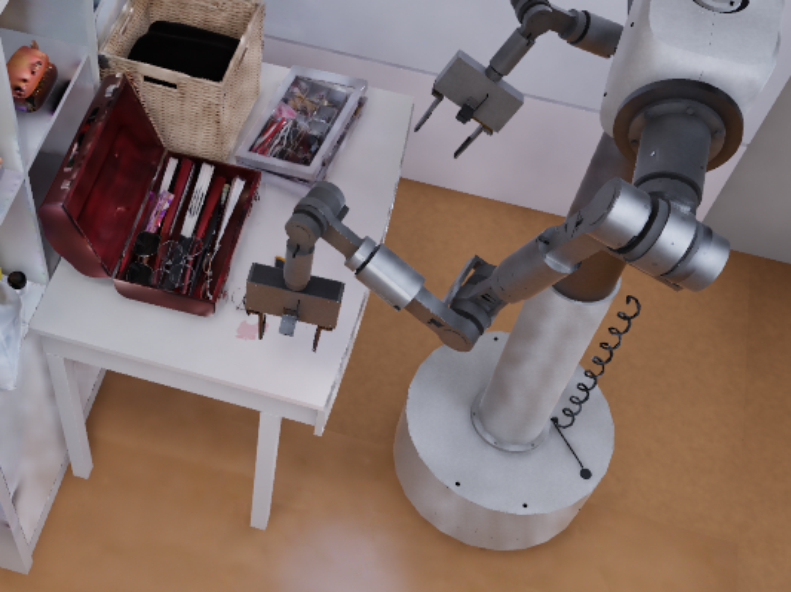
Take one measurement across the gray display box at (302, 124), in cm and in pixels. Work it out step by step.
Physical size: about 20.7 cm
Endpoints: (267, 104), (344, 148)
Size in pixels = sqrt((344 - 267)^2 + (148 - 104)^2) = 89 px
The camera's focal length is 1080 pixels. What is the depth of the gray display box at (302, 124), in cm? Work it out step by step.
Distance = focal length * physical size / size in pixels = 1080 * 20.7 / 89 = 251.2 cm
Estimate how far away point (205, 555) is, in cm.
272.3
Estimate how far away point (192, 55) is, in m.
2.35
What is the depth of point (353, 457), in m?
2.89
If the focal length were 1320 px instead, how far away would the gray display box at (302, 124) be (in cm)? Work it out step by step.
Distance = focal length * physical size / size in pixels = 1320 * 20.7 / 89 = 307.0 cm
